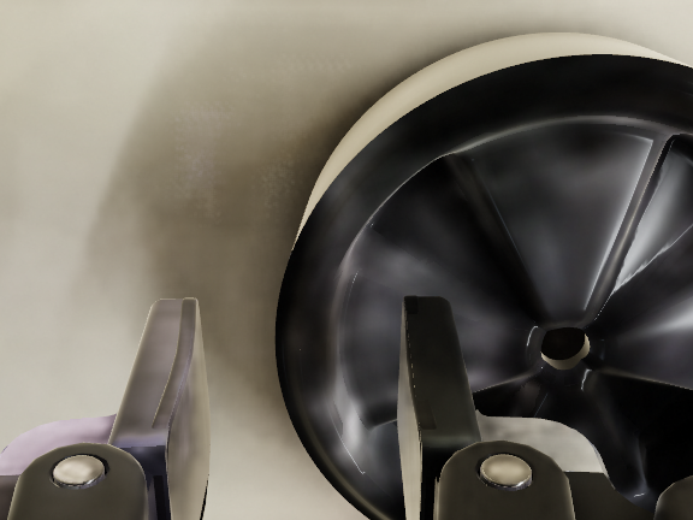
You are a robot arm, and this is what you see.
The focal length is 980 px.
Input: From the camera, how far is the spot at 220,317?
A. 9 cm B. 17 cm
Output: B.
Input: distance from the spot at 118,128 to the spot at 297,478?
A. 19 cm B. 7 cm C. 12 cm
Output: B.
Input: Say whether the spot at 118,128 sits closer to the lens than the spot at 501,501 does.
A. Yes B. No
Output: B.
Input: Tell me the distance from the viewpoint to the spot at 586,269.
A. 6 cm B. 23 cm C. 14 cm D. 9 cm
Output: C.
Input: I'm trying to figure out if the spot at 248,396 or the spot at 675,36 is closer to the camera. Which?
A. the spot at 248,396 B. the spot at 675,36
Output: B.
